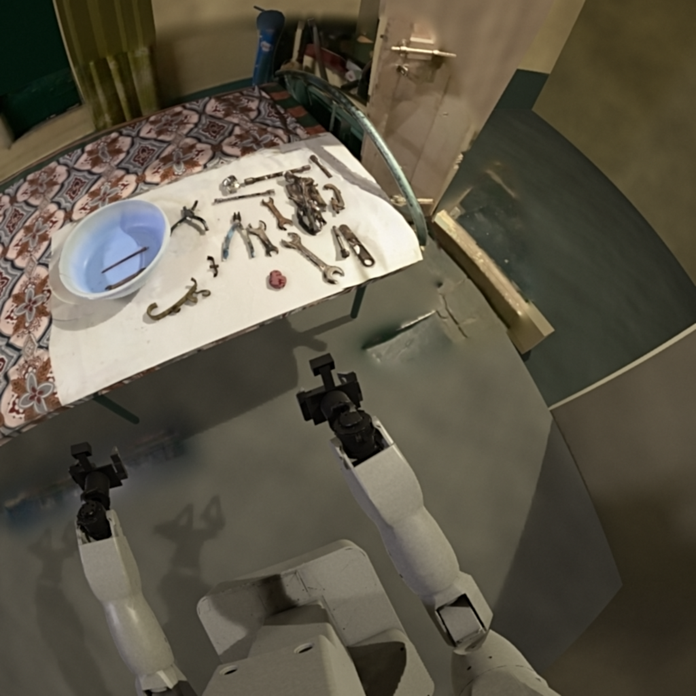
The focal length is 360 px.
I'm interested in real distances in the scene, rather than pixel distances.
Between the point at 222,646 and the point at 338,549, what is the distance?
440 millimetres

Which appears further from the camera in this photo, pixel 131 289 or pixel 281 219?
pixel 281 219

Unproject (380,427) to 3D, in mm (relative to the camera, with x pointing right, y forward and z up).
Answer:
(56, 603, -134)

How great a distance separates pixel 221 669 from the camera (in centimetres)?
35.8

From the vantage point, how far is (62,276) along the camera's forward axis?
688 mm

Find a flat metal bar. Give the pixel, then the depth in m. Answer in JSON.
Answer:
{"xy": [356, 247], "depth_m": 0.924}

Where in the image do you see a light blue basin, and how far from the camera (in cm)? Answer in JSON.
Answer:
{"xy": [110, 222], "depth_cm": 82.3}

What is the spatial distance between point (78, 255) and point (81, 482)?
1.920 feet

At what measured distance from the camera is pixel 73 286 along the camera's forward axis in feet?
2.267

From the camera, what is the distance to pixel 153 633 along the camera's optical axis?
452mm

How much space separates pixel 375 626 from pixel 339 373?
0.702 m

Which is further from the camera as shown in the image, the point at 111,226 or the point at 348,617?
the point at 111,226

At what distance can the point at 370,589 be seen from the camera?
0.818 meters

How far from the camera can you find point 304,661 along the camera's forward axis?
342 mm

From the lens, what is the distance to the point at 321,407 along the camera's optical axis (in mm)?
692

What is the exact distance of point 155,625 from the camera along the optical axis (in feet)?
1.551

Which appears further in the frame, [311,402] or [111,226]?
[111,226]

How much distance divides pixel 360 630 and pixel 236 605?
1.102 feet

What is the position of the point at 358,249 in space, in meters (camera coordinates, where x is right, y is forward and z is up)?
(0.028, 0.922, 0.257)

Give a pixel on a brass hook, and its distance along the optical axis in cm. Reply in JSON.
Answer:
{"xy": [194, 300], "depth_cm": 79.1}
